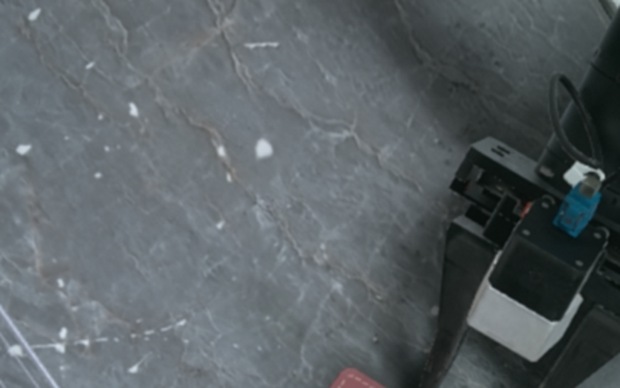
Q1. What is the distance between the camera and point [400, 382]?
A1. Approximately 141 cm.

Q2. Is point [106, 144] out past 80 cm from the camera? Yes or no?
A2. Yes.

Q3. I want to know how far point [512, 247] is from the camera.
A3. Approximately 127 cm.

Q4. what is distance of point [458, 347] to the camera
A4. Approximately 140 cm.

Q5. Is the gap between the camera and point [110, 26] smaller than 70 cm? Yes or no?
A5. No.

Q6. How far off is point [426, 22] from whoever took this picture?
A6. Approximately 147 cm.

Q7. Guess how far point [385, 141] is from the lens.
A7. Approximately 145 cm.

